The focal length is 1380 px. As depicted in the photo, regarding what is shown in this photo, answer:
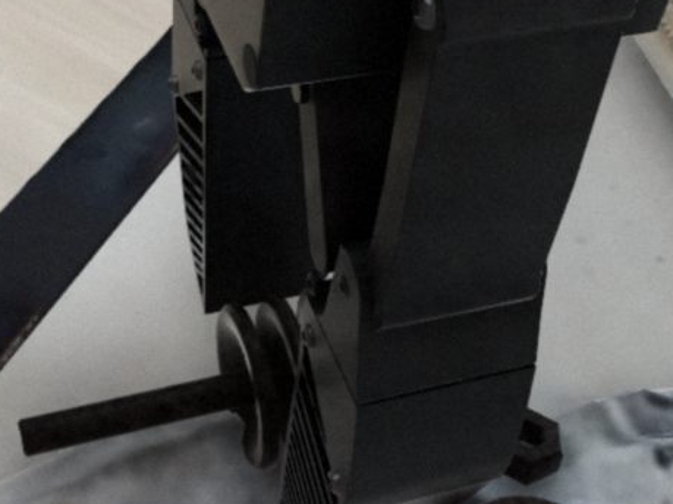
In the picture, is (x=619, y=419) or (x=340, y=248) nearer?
(x=340, y=248)

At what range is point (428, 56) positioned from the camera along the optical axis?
5.69 inches

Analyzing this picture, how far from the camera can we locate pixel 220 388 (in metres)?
0.258

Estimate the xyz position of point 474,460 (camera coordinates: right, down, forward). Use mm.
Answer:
(20, 31, 203)

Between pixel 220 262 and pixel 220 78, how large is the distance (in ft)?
0.143

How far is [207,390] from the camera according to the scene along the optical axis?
257 mm

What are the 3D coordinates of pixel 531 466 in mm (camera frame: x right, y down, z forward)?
(38, 42, 266)

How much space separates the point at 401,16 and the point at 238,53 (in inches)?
0.78

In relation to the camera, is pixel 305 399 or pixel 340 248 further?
pixel 305 399

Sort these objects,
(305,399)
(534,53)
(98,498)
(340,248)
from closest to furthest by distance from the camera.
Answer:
(534,53) < (340,248) < (305,399) < (98,498)

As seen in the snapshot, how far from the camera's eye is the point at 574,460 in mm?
274

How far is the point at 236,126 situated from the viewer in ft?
0.812

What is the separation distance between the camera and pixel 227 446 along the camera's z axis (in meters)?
0.267

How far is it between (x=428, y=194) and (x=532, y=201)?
0.015 metres

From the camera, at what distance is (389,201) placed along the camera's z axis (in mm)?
164

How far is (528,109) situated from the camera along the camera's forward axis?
0.154m

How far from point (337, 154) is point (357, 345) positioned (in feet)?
0.082
